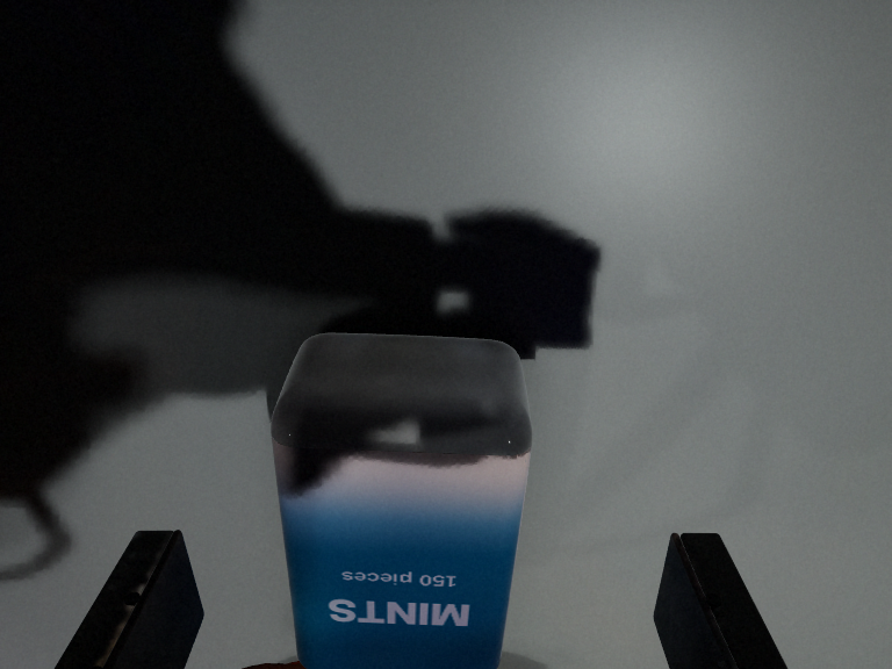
[request] For this frame, decide whether the end effector is aligned with the point at (209,288) to within 0.03m.
[reply] nope
[request] To point my fingers straight at the point at (562,668), up or down in my image?
[reply] down
[request] What's the remaining forward stroke to the point at (562,668)?
[reply] about 0.062m
[request] Forward distance along the gripper's axis, fingertips to the point at (871,497)?
[reply] about 0.060m
[request] How far forward along the gripper's axis does the point at (209,288) sit relative to the gripper's fingertips?
[reply] about 0.062m
[request] Quick one: lateral offset from the jaws to the point at (871,497)?
[reply] right by 0.133m
